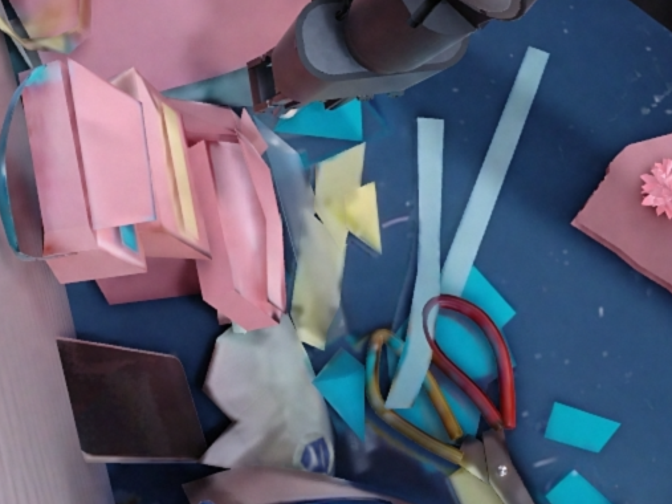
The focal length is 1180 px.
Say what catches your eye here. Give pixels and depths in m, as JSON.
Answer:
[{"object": "pink paper bag", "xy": [90, 134], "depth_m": 0.627}, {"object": "small teal paper scrap", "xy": [558, 429], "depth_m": 0.782}, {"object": "teal folded paper", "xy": [339, 376], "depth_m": 0.786}, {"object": "black phone", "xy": [118, 391], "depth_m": 0.709}]

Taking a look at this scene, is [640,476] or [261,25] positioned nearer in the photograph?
[640,476]

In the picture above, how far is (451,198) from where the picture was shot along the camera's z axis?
0.833m

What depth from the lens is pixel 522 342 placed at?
802 millimetres

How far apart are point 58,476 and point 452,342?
0.327m

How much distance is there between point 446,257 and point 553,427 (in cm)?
13.4

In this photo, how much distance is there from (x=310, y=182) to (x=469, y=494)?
23.9 cm

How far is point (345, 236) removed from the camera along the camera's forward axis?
821 millimetres

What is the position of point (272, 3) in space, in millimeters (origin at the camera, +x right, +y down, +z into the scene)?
(-47, -184, 876)

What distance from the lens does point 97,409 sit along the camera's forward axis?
683 mm

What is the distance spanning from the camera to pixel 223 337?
0.780 m

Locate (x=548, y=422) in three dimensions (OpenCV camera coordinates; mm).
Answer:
(139, 112, 784)

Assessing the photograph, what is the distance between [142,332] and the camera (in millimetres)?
800

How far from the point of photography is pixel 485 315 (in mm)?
798

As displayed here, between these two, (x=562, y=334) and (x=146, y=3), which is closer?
(x=562, y=334)

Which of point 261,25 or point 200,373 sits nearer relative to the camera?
point 200,373

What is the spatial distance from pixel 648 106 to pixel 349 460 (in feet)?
1.092

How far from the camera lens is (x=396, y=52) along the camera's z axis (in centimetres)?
54.8
